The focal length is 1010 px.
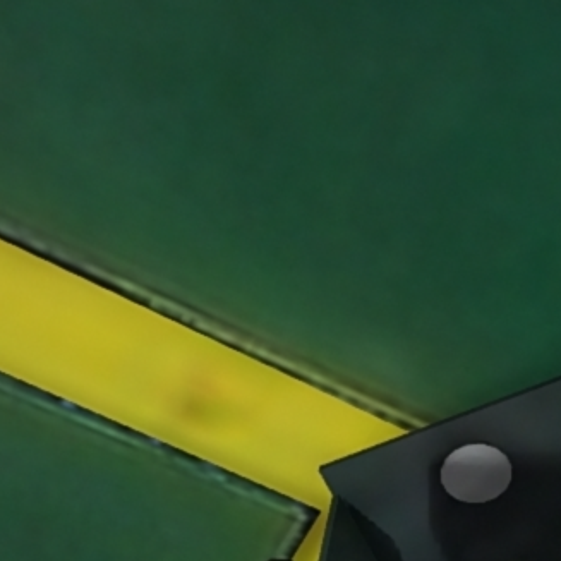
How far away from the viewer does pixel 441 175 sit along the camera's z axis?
13.4cm

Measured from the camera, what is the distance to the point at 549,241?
0.136 m

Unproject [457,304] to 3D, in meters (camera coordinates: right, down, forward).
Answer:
(0.025, 0.003, 0.142)

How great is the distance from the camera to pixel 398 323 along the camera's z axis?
0.145m

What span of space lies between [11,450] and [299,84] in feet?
0.251

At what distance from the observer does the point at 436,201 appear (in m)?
0.136

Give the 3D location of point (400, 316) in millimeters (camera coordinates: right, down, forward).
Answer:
(17, 5, 144)

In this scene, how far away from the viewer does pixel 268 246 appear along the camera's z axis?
142 millimetres

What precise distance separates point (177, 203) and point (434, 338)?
0.041m

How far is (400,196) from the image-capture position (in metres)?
0.136

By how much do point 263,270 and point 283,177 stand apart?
0.014 meters

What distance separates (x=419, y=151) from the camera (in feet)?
0.436

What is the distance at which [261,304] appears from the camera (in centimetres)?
14.6

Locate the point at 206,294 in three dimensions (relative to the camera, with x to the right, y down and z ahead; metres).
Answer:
(-0.010, 0.002, 0.146)

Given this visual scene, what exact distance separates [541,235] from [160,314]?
0.181 ft

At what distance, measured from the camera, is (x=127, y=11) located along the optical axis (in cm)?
13.0
